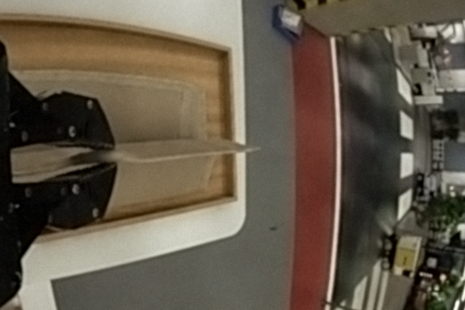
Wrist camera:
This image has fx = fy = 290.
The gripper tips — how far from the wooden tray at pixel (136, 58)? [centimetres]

21.5 cm

